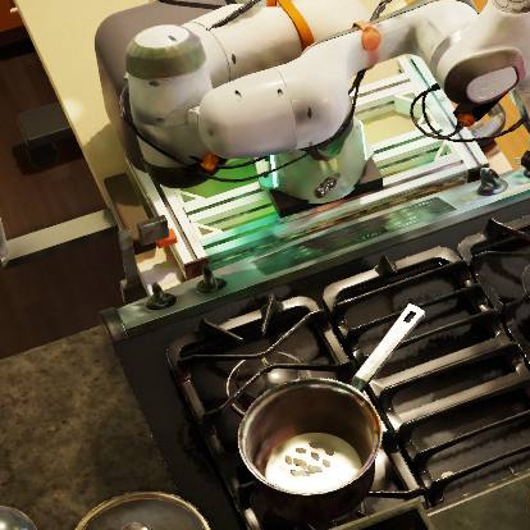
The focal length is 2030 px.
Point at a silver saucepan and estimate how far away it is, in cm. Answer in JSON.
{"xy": [289, 403], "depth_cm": 264.1}
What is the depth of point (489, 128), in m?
3.220
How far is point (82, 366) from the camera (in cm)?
283.7
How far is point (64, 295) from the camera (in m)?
4.116
